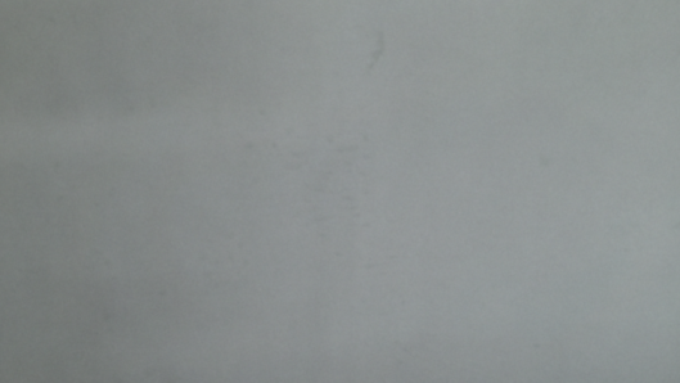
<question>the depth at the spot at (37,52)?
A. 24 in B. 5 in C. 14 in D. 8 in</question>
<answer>D</answer>
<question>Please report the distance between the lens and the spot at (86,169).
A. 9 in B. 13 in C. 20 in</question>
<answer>A</answer>
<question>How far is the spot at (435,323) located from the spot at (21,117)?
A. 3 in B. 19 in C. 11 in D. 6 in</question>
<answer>D</answer>
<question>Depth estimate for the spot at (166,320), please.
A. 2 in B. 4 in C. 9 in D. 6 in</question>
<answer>C</answer>
